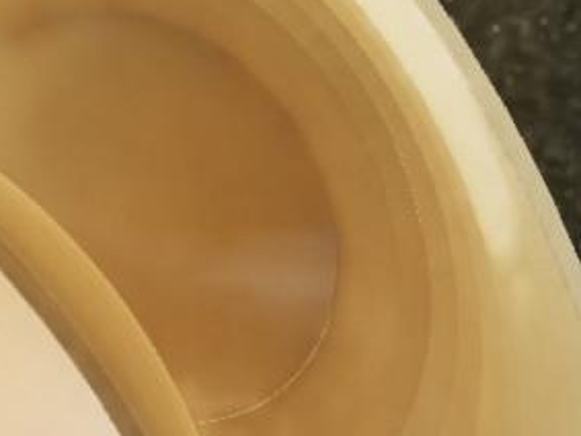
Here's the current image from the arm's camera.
Give the range difference of the point at (257, 400) relative to the point at (518, 247).
9.4 centimetres
Tell me the distance between the point at (257, 400) and the point at (40, 52).
7.2 centimetres
From this vantage point, how far off is the point at (107, 288)?
9.1 centimetres
Tell me how much more distant the point at (520, 114) is than the point at (481, 114).
8.7 centimetres
Determine whether the point at (48, 17) is located at a distance greater than 30 centimetres from the camera. Yes or no?
No
camera to the point at (40, 52) distance pls
16.0 centimetres
Say how far the point at (48, 17) is from the point at (518, 247).
10.6 centimetres
Checking: how far is the point at (481, 114) from the point at (520, 114)?
9.1 centimetres
